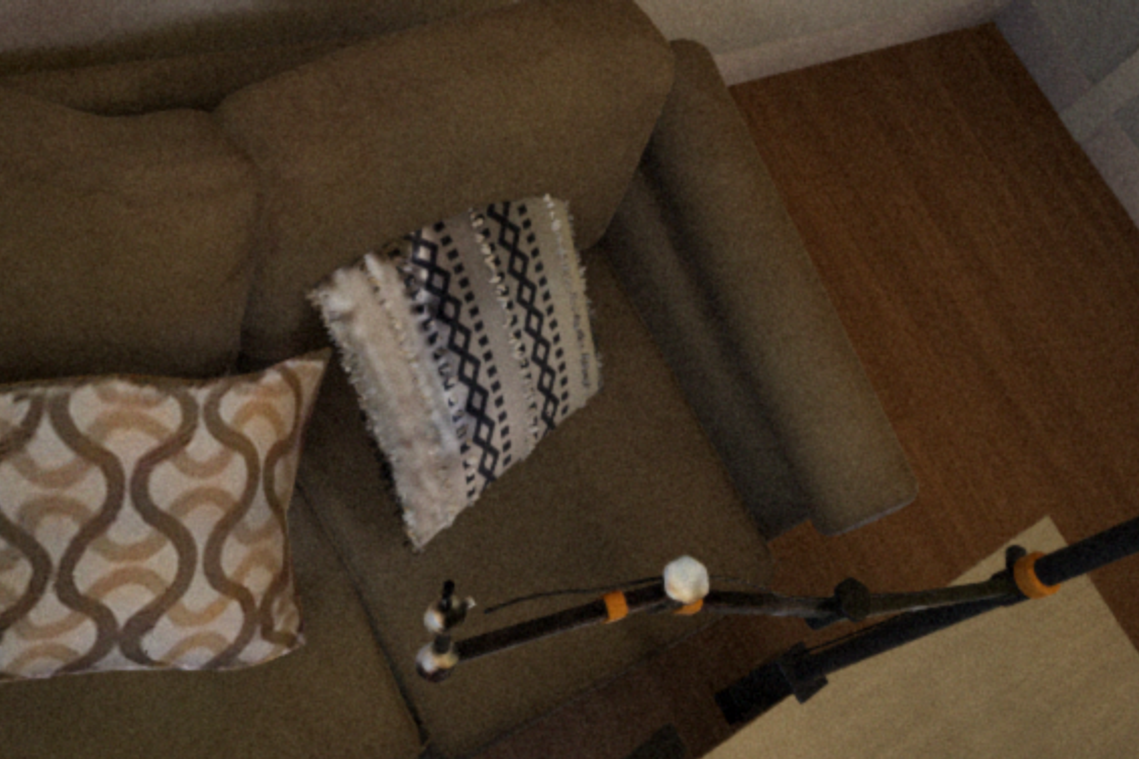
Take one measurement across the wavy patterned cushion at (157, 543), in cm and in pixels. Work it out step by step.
Physical size ≈ 36.4 cm
Opposite edges: (148, 375), (165, 669)
Size in pixels = √((165 - 148)² + (669 - 375)²) = 294 px
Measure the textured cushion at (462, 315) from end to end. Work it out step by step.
Physical size ≈ 38.0 cm
Opposite edges: (427, 226), (521, 462)
Size in pixels = √((521 - 427)² + (462 - 226)²) = 254 px
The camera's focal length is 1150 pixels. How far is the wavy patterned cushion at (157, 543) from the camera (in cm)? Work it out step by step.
Depth = focal length · physical size / size in pixels = 1150 · 36.4 / 294 = 142.4 cm
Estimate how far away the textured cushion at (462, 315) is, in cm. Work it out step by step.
Depth = focal length · physical size / size in pixels = 1150 · 38.0 / 254 = 172.0 cm
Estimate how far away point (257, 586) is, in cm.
147.2
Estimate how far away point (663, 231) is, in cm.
207.8
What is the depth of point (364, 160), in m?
1.46
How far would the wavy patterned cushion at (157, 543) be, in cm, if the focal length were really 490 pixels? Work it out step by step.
Depth = focal length · physical size / size in pixels = 490 · 36.4 / 294 = 60.7 cm
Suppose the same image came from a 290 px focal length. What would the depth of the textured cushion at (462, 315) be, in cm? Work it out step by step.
Depth = focal length · physical size / size in pixels = 290 · 38.0 / 254 = 43.4 cm
